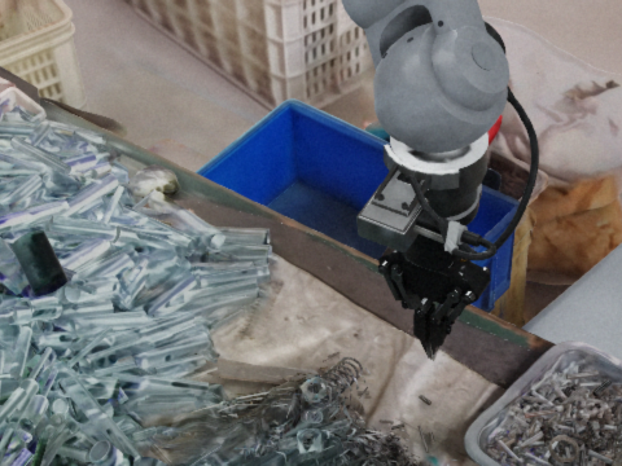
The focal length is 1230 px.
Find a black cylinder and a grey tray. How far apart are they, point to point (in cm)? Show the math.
Black cylinder: pixel (42, 280), depth ≈ 112.2 cm
Grey tray: pixel (605, 364), depth ≈ 112.4 cm
Offset in the image plane ≈ 52.1 cm
Depth offset = 112.4 - 112.2 = 0.2 cm
Straight-line distance = √(offset in the image plane² + depth offset²) = √(52.1² + 0.2²) = 52.1 cm
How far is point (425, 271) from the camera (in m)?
1.027
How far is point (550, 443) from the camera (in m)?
1.054
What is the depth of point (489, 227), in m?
1.645
